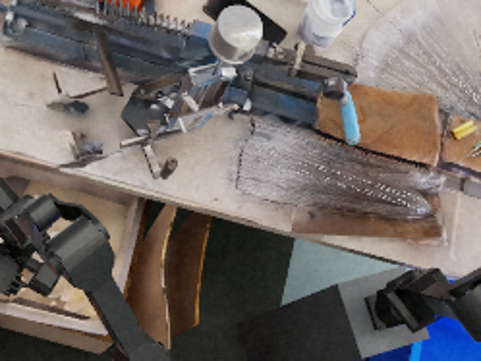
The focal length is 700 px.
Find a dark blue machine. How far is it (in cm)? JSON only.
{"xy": [213, 58], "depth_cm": 121.6}
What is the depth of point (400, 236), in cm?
129.9
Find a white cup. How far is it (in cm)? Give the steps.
Pixel: (319, 27)
Edges: (307, 5), (343, 28)
Apparent size = √((343 - 307)² + (28 - 5)²) = 43 px
Real size ≈ 7.8 cm
Depth = focal length · real size / apparent size = 700 · 7.8 / 43 = 127.0 cm
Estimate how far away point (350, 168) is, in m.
1.290
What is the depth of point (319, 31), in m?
1.297
